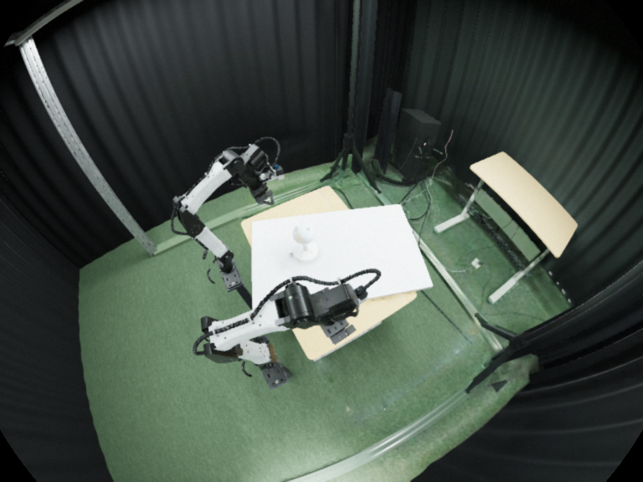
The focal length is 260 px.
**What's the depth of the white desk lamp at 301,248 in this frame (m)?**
1.17 m.

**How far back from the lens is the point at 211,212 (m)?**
2.12 m.

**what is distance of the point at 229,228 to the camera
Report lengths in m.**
2.02 m.

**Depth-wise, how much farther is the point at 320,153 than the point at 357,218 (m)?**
1.04 m.

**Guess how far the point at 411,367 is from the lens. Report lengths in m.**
1.39 m.

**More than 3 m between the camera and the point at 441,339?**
No.

